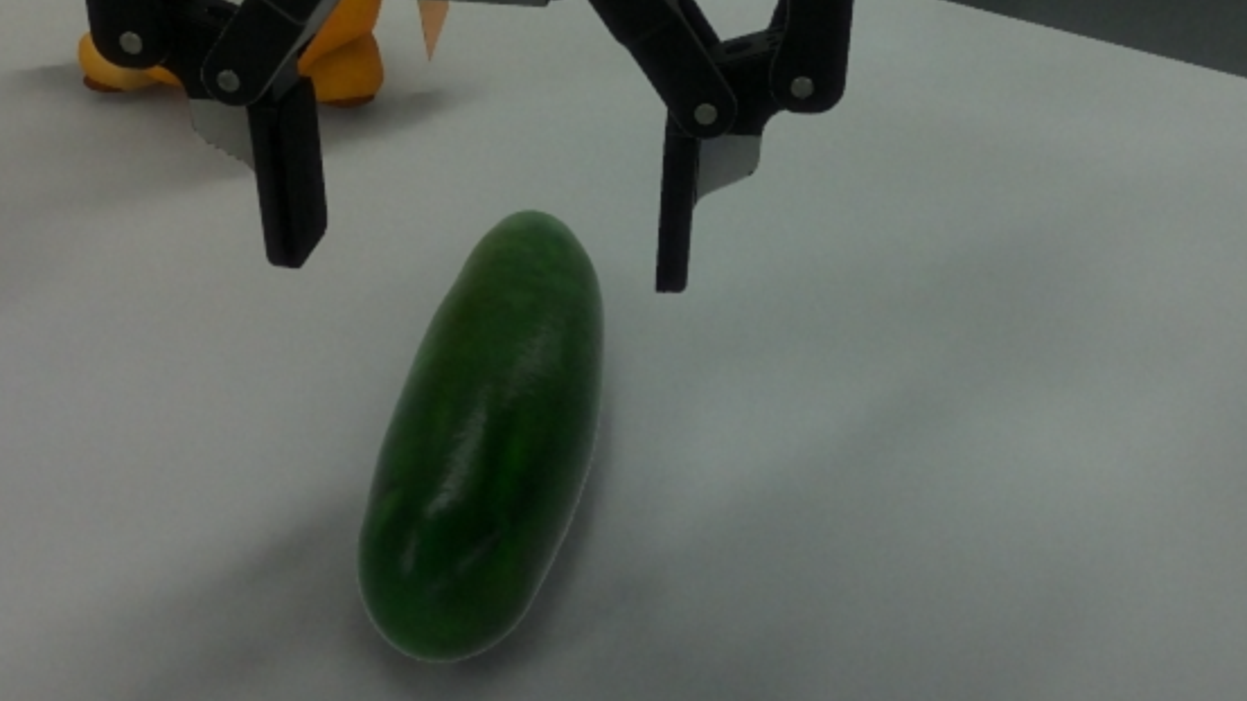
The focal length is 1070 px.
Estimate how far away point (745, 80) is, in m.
0.209
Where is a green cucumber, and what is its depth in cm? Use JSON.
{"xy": [483, 515], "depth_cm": 21.5}
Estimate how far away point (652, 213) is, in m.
0.417
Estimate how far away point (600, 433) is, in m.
0.293
